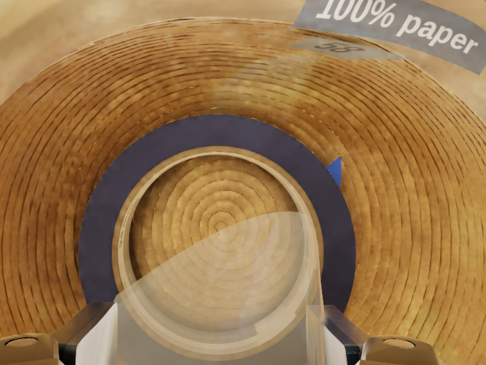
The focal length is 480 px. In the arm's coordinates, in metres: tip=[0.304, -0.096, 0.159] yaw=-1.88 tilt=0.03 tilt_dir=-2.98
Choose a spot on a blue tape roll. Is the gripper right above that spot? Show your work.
Blue tape roll: at (338, 239)
Spot straight below the gripper: (214, 275)
Gap right in the image ~ 0.049 m
Gap up in the image ~ 0.019 m
Image right, in the arm's axes = (cos(yaw), sin(yaw)) = (cos(-1.88), sin(-1.88)) = (-0.304, -0.953)
Image up, in the arm's axes = (-sin(yaw), cos(yaw)) = (0.953, -0.304)
Move = gap right * image right + gap up * image up = 0.049 * (-0.304, -0.953) + 0.019 * (0.953, -0.304) = (0.003, -0.052) m
Target = tip + move = (0.304, -0.096) + (0.003, -0.052) = (0.307, -0.148) m
Distance to move = sqrt(0.003**2 + (-0.052)**2) = 0.052 m
Lined up (within 0.02 m)? 0.052 >= 0.02, so no
